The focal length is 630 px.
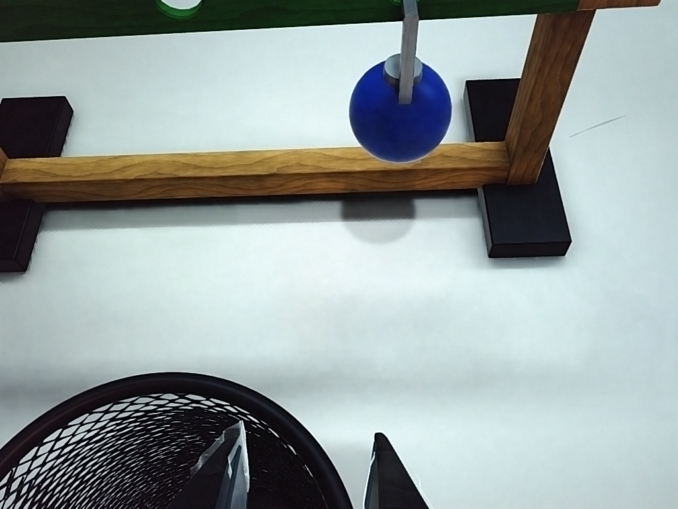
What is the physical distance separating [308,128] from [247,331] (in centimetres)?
11.6

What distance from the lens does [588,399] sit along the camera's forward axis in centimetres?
24.3

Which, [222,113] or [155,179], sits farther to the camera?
[222,113]

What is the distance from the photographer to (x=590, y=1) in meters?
0.173

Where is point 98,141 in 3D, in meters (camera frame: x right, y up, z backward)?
(-0.124, 0.058, -0.326)

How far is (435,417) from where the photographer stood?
0.242 m

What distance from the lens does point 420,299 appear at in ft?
0.884

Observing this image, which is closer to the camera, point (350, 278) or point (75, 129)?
point (350, 278)

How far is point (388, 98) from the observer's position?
0.633ft

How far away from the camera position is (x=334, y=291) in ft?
0.897

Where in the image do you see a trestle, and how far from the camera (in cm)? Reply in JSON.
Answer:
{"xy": [510, 131], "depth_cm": 27.1}

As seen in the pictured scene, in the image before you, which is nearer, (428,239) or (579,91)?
(428,239)

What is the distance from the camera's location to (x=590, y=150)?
0.308 metres

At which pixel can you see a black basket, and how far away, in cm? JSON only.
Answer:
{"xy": [274, 493], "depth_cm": 22.8}

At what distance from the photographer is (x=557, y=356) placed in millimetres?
253

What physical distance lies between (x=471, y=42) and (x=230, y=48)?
13.6 centimetres

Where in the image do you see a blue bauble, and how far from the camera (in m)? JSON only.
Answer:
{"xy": [398, 114], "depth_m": 0.193}

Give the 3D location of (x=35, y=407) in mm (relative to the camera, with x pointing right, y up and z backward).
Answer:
(-121, -61, -252)

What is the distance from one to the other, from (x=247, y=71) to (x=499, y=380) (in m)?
0.213

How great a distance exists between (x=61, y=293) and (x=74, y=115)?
0.359 feet
